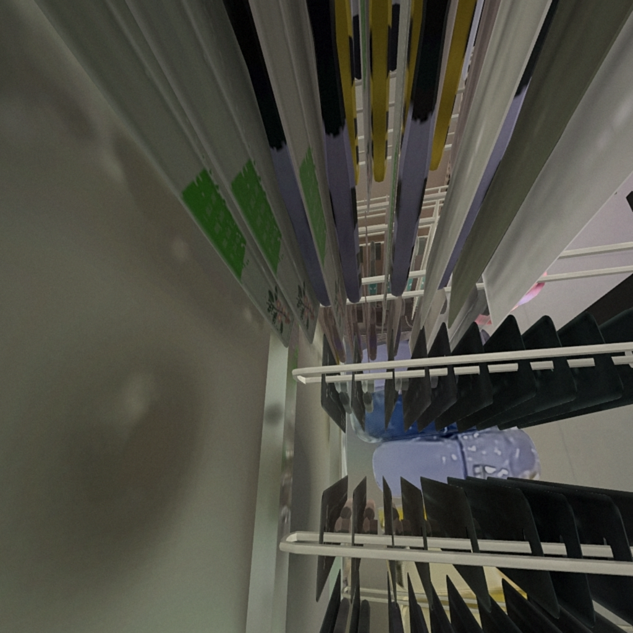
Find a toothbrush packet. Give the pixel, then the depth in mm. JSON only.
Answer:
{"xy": [319, 161], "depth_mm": 105}

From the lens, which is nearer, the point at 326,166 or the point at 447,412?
the point at 326,166

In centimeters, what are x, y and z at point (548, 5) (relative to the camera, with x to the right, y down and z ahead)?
(3.7, -4.9, 5.1)

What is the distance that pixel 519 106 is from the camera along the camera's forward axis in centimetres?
8.9

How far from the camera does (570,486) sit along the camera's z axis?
9.36 inches

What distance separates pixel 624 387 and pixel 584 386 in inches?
0.83

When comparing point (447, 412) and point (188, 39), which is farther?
point (447, 412)

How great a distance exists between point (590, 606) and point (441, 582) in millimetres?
573

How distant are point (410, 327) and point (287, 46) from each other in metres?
0.818

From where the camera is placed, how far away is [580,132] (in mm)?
100

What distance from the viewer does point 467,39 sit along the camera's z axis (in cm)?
15.2

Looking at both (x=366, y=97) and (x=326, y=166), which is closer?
(x=326, y=166)

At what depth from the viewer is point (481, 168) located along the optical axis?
0.083 m

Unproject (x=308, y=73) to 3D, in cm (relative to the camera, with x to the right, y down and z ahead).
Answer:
(-0.2, -6.4, 8.6)

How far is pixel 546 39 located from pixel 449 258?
6.5 cm

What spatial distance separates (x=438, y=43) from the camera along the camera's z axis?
0.074 metres

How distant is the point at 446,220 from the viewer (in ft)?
0.446

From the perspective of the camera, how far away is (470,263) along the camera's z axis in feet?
0.491
